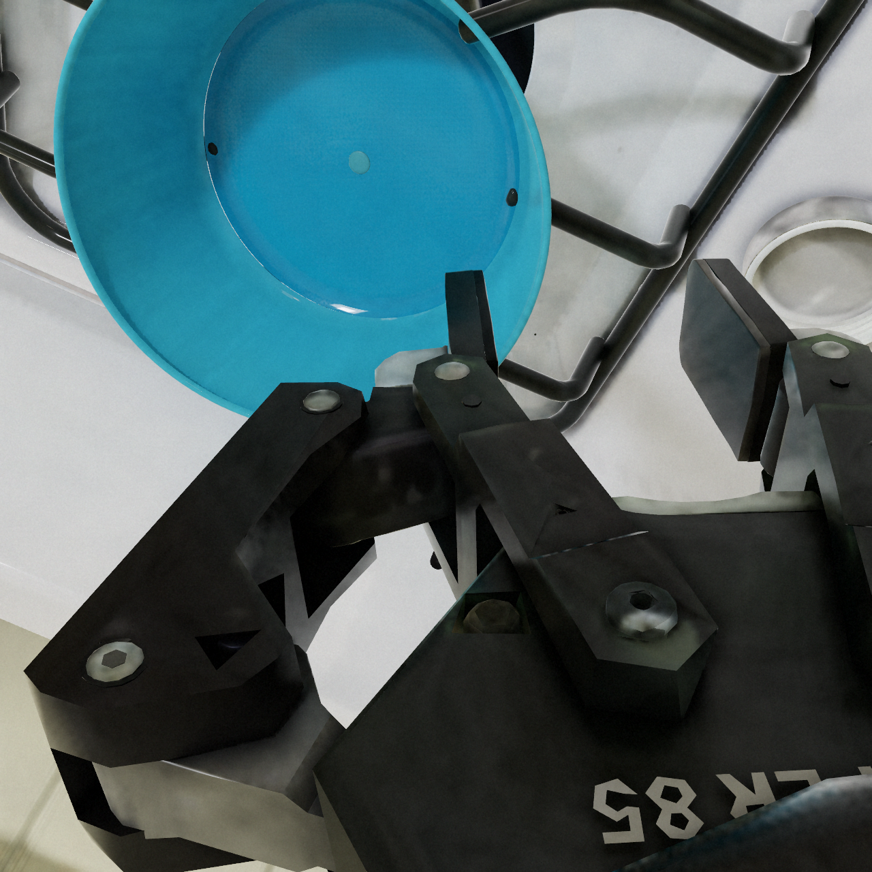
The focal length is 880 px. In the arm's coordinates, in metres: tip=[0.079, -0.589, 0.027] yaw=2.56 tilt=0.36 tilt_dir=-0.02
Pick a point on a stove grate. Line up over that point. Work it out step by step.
Stove grate: pixel (678, 243)
Where the gripper would land: (643, 61)
Error right in the picture ≈ 0.019 m
Error up in the picture ≈ -0.032 m
Picture right, in the arm's axes = (cos(yaw), sin(yaw)) = (cos(2.56), sin(2.56)) = (-0.836, 0.549)
Picture up, in the arm's axes = (-sin(yaw), cos(yaw)) = (-0.549, -0.836)
Move = error right × picture right + error up × picture up = 0.019 × (-0.836, 0.549) + (-0.032) × (-0.549, -0.836) = (0.002, 0.037) m
Target = tip + move = (0.079, -0.589) + (0.002, 0.037) = (0.081, -0.552) m
Distance to move = √(0.002² + 0.037²) = 0.037 m
Lined up before the move (within 0.02 m)? 0.037 ≥ 0.02, so no
